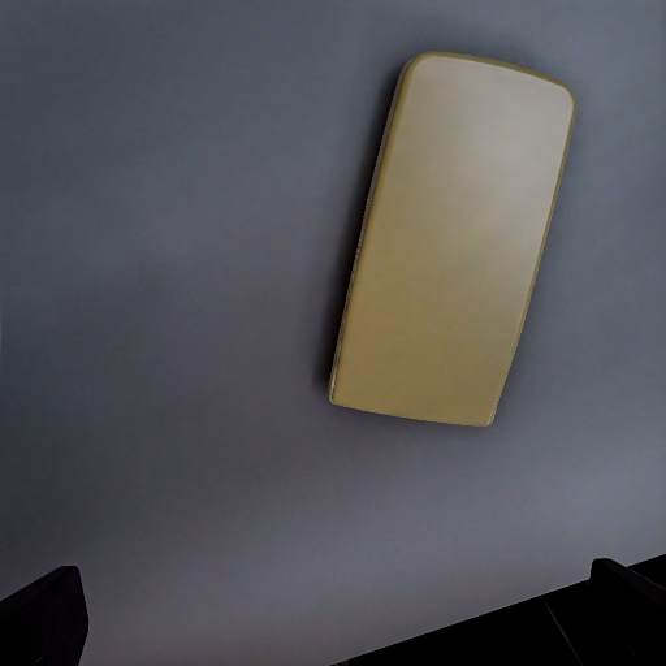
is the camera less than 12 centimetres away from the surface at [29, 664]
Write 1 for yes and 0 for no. 1
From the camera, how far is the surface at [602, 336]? ~29.2 centimetres
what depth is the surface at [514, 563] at ~32.8 centimetres
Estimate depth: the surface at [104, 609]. ~31.4 centimetres
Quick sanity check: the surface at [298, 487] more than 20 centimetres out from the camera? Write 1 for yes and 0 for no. 1
